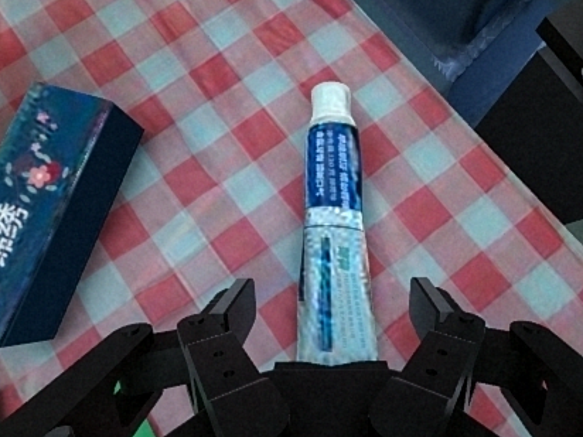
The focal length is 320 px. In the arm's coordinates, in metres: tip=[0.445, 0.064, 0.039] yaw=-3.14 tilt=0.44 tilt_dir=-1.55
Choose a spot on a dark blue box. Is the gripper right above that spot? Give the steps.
Dark blue box: pixel (60, 153)
Going straight down, the gripper lands at: (333, 295)
Gap right in the picture ≈ -0.167 m
Gap up in the picture ≈ 0.086 m
Picture right, in the arm's axes = (cos(yaw), sin(yaw)) = (cos(-3.14), sin(-3.14)) = (-1.000, -0.002)
Picture up, in the arm's axes = (-sin(yaw), cos(yaw)) = (0.002, -1.000)
Move = gap right · picture right + gap up · picture up = -0.167 · (-1.000, -0.002) + 0.086 · (0.002, -1.000) = (0.167, -0.086) m
Target = tip + move = (0.445, 0.064) + (0.167, -0.086) = (0.612, -0.022) m
Length of the move = √(0.167² + (-0.086)²) = 0.188 m
Lined up (within 0.02 m)? 0.188 ≥ 0.02, so no
